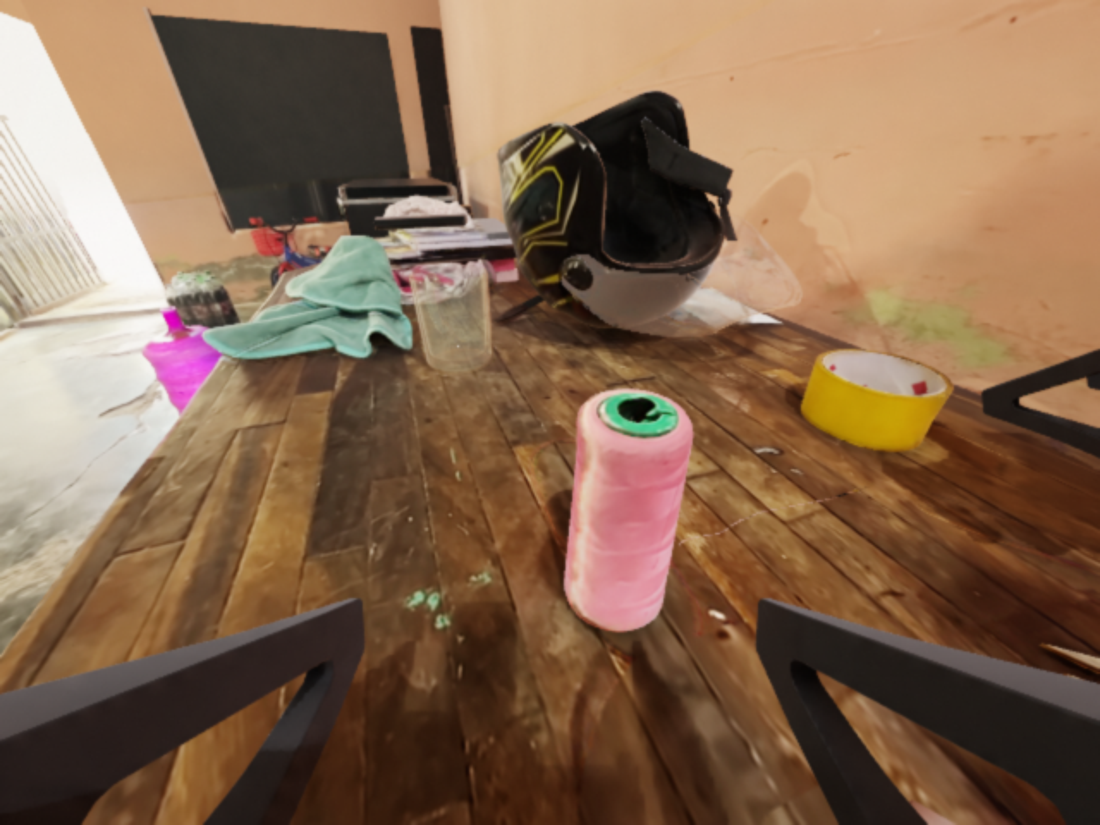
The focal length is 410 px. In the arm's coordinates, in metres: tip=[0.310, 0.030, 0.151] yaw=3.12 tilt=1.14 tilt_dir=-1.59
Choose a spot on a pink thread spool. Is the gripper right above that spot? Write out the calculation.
Pink thread spool: pixel (624, 588)
Where the gripper would land: (559, 773)
Error right in the picture ≈ 0.029 m
Error up in the picture ≈ 0.052 m
Picture right, in the arm's axes = (cos(yaw), sin(yaw)) = (cos(3.12), sin(3.12)) = (-1.000, 0.022)
Picture up, in the arm's axes = (-sin(yaw), cos(yaw)) = (-0.022, -1.000)
Move = error right · picture right + error up · picture up = 0.029 · (-1.000, 0.022) + 0.052 · (-0.022, -1.000) = (-0.030, -0.051) m
New position = tip + move = (0.310, 0.030) + (-0.030, -0.051) = (0.280, -0.021) m
Distance to move = √((-0.030)² + (-0.051)²) = 0.059 m
Lined up (within 0.02 m)? 0.059 ≥ 0.02, so no
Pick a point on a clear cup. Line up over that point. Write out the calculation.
Clear cup: pixel (451, 310)
Where the gripper would land: (559, 773)
Error right in the picture ≈ -0.101 m
Error up in the picture ≈ 0.339 m
Picture right, in the arm's axes = (cos(yaw), sin(yaw)) = (cos(3.12), sin(3.12)) = (-1.000, 0.022)
Picture up, in the arm's axes = (-sin(yaw), cos(yaw)) = (-0.022, -1.000)
Move = error right · picture right + error up · picture up = -0.101 · (-1.000, 0.022) + 0.339 · (-0.022, -1.000) = (0.094, -0.341) m
New position = tip + move = (0.310, 0.030) + (0.094, -0.341) = (0.404, -0.311) m
Distance to move = √(0.094² + (-0.341)²) = 0.354 m
Lined up already (within 0.02 m)? 0.354 ≥ 0.02, so no
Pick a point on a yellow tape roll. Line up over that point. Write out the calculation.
Yellow tape roll: pixel (873, 411)
Where the gripper would land: (559, 773)
Error right in the picture ≈ 0.242 m
Error up in the picture ≈ 0.204 m
Picture right, in the arm's axes = (cos(yaw), sin(yaw)) = (cos(3.12), sin(3.12)) = (-1.000, 0.022)
Picture up, in the arm's axes = (-sin(yaw), cos(yaw)) = (-0.022, -1.000)
Move = error right · picture right + error up · picture up = 0.242 · (-1.000, 0.022) + 0.204 · (-0.022, -1.000) = (-0.246, -0.199) m
New position = tip + move = (0.310, 0.030) + (-0.246, -0.199) = (0.064, -0.169) m
Distance to move = √((-0.246)² + (-0.199)²) = 0.316 m
Lined up already (within 0.02 m)? 0.316 ≥ 0.02, so no
